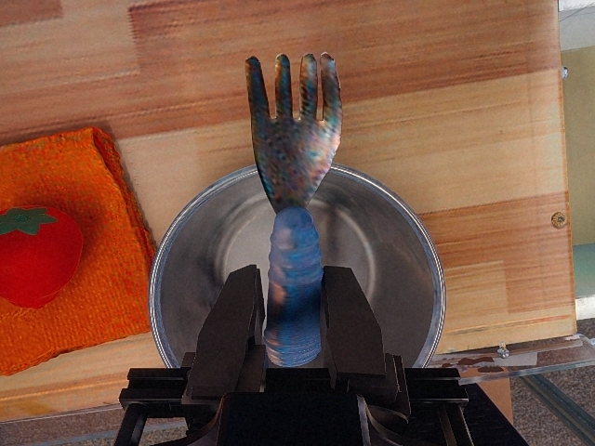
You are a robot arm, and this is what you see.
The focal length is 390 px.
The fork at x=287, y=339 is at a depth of 149 millimetres.
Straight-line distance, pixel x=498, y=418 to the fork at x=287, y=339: 484 millimetres.
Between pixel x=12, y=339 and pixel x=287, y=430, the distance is 187 millimetres.
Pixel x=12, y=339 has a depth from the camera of 195 millimetres.
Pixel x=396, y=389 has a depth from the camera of 103 millimetres.
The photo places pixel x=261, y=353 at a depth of 115 millimetres.
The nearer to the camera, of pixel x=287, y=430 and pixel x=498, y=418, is pixel x=287, y=430.
